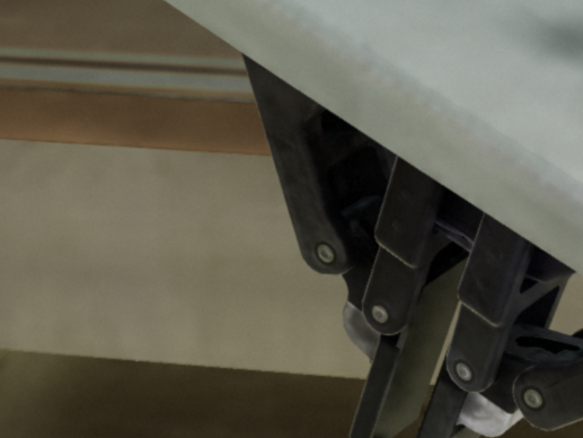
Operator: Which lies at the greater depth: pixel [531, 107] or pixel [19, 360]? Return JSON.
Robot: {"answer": "pixel [19, 360]"}
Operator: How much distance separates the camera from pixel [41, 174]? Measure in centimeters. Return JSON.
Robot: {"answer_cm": 63.8}
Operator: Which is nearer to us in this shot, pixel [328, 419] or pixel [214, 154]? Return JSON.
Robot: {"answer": "pixel [214, 154]"}
